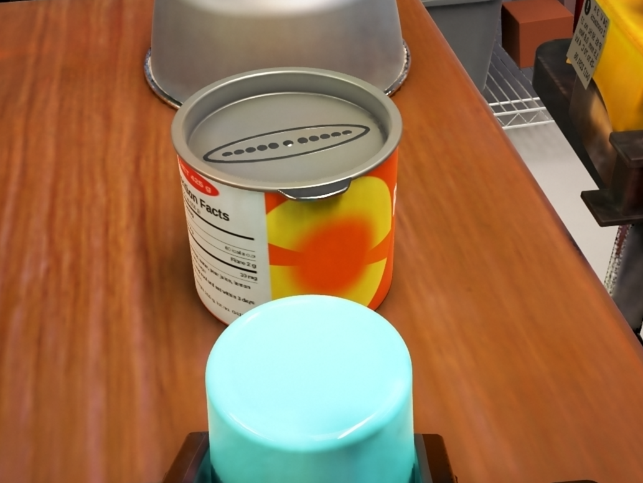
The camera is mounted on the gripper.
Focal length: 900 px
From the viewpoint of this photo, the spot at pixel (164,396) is 253 mm away.
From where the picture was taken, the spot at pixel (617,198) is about 293 mm away.
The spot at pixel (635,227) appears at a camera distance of 300 mm.
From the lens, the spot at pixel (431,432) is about 241 mm away.
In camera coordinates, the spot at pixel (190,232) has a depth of 266 mm.
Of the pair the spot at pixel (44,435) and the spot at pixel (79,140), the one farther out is the spot at pixel (79,140).
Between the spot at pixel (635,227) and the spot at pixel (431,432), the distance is 112 mm.
